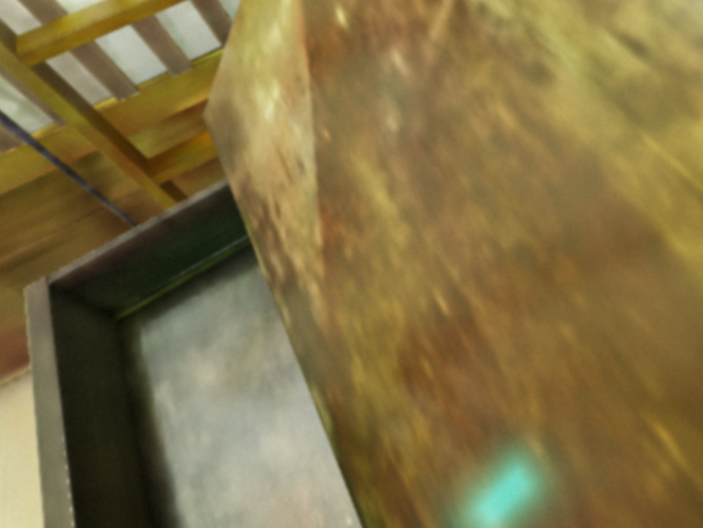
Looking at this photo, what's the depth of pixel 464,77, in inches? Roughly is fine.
Somewhere near 11in.
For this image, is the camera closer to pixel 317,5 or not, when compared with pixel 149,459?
Yep.
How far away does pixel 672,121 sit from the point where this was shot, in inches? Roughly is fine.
About 7in from the camera.
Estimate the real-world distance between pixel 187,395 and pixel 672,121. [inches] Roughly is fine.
21in
